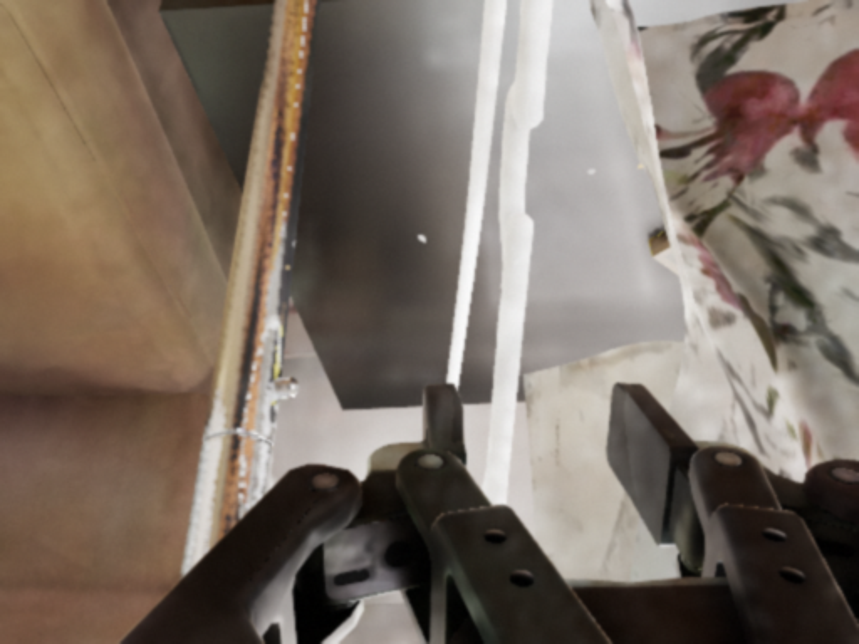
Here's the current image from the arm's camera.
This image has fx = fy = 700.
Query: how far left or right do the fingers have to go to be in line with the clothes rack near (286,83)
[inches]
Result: 3.4 in to the left or so.
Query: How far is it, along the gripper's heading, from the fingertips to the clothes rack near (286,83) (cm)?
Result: Still 20.2 cm.
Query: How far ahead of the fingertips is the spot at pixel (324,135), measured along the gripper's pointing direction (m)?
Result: 0.370 m more.
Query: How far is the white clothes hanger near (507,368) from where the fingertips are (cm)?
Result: It's 2.3 cm.
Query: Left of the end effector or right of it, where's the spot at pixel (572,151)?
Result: For the spot at pixel (572,151), it's right.
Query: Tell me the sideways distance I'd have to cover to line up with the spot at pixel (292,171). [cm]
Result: About 7.9 cm to the left.
